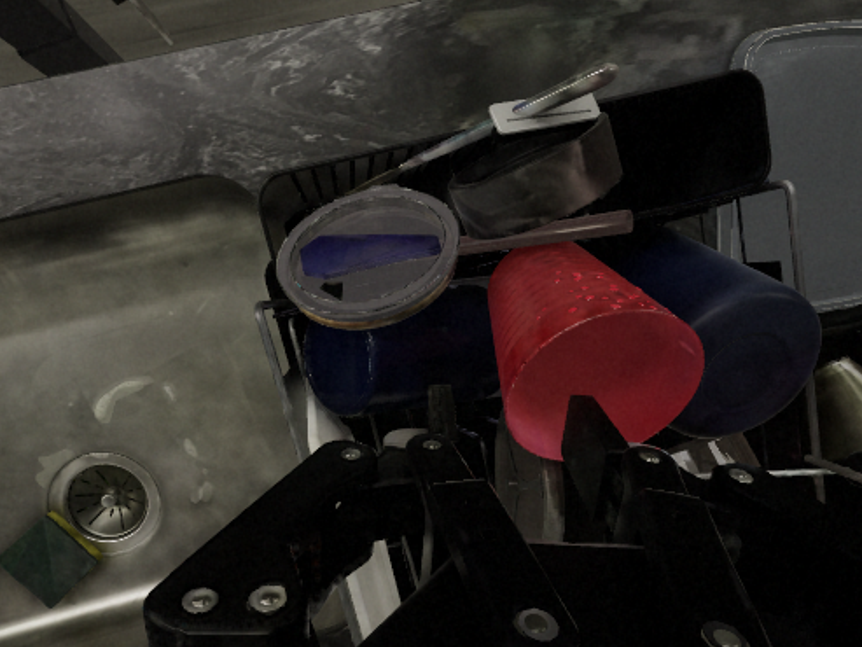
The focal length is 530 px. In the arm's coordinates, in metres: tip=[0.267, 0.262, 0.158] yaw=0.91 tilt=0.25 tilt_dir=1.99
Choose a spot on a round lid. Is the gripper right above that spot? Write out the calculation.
Round lid: pixel (364, 282)
Where the gripper would land: (445, 368)
Error right in the image ≈ -0.045 m
Error up in the image ≈ 0.042 m
Image right, in the arm's axes = (cos(yaw), sin(yaw)) = (cos(0.91), sin(0.91)) = (0.614, 0.790)
Image up, in the arm's axes = (-sin(yaw), cos(yaw)) = (-0.790, 0.614)
Move = error right · image right + error up · image up = -0.045 · (0.614, 0.790) + 0.042 · (-0.790, 0.614) = (-0.061, -0.010) m
Target = tip + move = (0.267, 0.262) + (-0.061, -0.010) = (0.206, 0.252) m
Distance to move = √((-0.061)² + (-0.010)²) = 0.062 m
Lined up (within 0.02 m)? 0.062 ≥ 0.02, so no
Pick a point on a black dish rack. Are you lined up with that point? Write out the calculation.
Black dish rack: pixel (778, 438)
Where the gripper would land: (445, 368)
Error right in the image ≈ 0.213 m
Error up in the image ≈ -0.039 m
Image right, in the arm's axes = (cos(yaw), sin(yaw)) = (cos(0.91), sin(0.91)) = (0.614, 0.790)
Image up, in the arm's axes = (-sin(yaw), cos(yaw)) = (-0.790, 0.614)
Move = error right · image right + error up · image up = 0.213 · (0.614, 0.790) + (-0.039) · (-0.790, 0.614) = (0.162, 0.144) m
Target = tip + move = (0.267, 0.262) + (0.162, 0.144) = (0.429, 0.406) m
Distance to move = √(0.162² + 0.144²) = 0.217 m
Lined up (within 0.02 m)? 0.217 ≥ 0.02, so no
